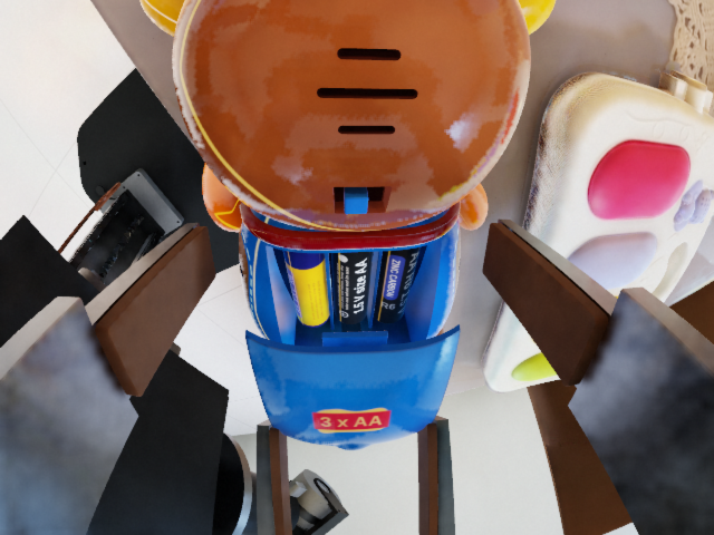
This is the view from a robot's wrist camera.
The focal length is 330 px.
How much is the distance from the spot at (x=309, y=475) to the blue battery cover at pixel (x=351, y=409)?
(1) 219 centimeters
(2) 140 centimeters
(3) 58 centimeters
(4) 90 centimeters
3
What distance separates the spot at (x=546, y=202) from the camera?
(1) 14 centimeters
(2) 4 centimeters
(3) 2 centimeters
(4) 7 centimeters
1
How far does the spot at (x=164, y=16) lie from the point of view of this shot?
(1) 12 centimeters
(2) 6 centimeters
2
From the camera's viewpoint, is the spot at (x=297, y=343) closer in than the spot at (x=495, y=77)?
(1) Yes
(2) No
2
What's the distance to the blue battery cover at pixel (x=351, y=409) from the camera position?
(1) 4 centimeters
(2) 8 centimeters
2
